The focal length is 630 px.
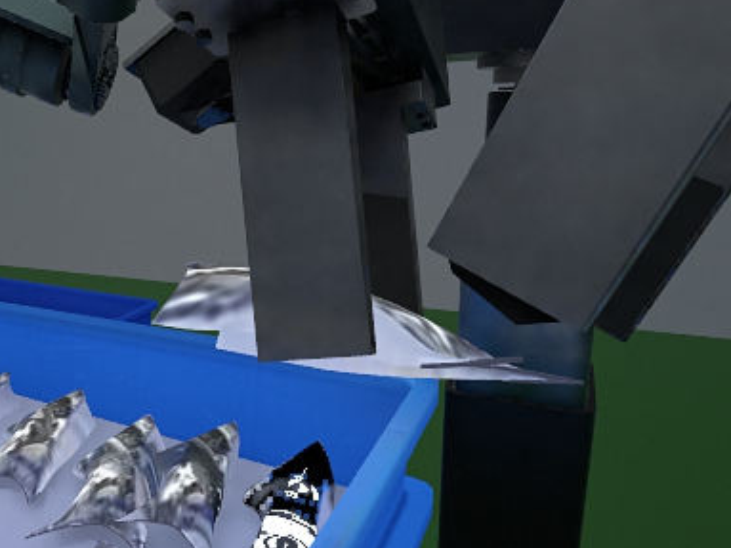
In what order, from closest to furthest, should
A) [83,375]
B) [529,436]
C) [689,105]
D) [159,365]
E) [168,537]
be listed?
[689,105] < [168,537] < [159,365] < [83,375] < [529,436]

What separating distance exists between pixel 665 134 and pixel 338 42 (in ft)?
0.21

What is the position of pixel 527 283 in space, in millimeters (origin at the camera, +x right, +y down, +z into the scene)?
(21, 1, 93)

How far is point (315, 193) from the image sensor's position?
0.416 feet

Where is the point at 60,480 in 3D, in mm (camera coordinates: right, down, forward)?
(-202, 137, 384)

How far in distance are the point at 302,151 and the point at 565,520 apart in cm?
65.1

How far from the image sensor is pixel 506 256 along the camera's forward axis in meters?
0.09

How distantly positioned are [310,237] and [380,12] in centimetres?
6.9

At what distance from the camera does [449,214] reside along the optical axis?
0.10m

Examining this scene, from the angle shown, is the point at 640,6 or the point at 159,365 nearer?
the point at 640,6

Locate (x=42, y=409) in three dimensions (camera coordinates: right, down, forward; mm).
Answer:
(-237, 100, 426)

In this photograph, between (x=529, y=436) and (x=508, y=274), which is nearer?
(x=508, y=274)

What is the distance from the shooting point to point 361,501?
0.25 meters

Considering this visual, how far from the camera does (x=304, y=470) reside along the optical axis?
36.8cm

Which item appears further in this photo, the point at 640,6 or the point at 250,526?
the point at 250,526

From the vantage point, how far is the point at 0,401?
0.46m

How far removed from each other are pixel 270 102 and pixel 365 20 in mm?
41

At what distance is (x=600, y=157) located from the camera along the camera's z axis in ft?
0.29

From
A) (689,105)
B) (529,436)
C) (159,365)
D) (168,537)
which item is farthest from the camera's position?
(529,436)

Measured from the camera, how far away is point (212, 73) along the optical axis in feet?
0.53

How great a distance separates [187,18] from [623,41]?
78 mm

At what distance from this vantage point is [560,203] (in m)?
0.09

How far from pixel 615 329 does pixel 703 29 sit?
0.318 ft
